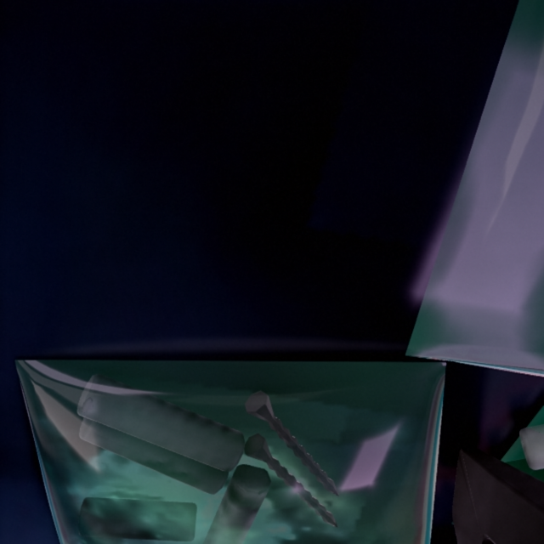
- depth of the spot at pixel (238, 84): 68 mm
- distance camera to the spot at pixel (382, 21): 64 mm
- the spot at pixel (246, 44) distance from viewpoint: 66 mm
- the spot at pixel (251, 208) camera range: 78 mm
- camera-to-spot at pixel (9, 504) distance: 119 mm
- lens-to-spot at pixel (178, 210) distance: 78 mm
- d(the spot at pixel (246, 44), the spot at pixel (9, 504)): 95 mm
